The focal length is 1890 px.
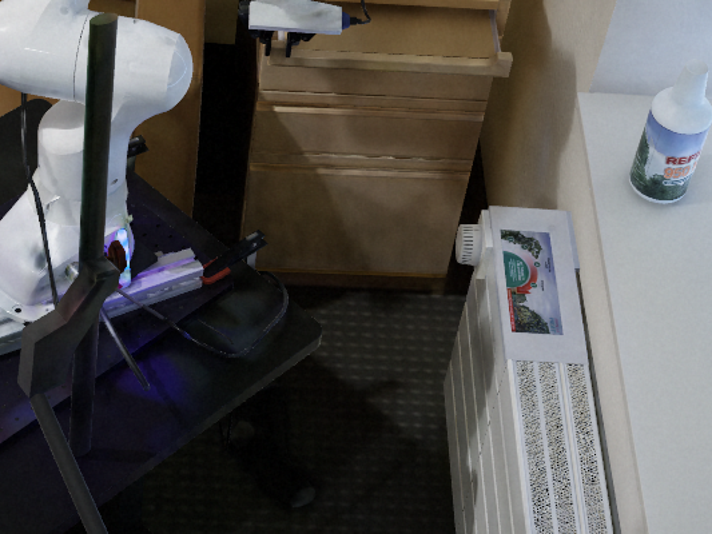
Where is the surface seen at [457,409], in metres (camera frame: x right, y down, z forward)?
(0.164, 0.230, 3.065)

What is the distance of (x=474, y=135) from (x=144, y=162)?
0.583 meters

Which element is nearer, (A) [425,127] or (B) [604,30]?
(B) [604,30]

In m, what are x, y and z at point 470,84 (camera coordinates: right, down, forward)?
(0.190, -0.302, 3.135)

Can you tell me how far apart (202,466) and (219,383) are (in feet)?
2.771

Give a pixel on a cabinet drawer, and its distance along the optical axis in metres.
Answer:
(386, 234), 3.401 metres

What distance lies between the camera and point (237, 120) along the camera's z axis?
11.877ft

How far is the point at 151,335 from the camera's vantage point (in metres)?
2.454

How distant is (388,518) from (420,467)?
12.6 centimetres

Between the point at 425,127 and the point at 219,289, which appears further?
the point at 425,127

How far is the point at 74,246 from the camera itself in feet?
7.771

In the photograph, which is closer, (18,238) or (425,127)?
(18,238)

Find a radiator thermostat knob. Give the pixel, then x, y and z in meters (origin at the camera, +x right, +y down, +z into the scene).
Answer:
[469,242], at (0.172, -0.037, 2.863)

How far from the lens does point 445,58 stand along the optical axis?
297.4cm

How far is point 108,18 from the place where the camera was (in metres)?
1.769

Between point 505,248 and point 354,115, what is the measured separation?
465 millimetres

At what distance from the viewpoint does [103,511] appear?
3.003 m

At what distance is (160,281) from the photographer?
8.087 ft

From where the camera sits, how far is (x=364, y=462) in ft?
10.822
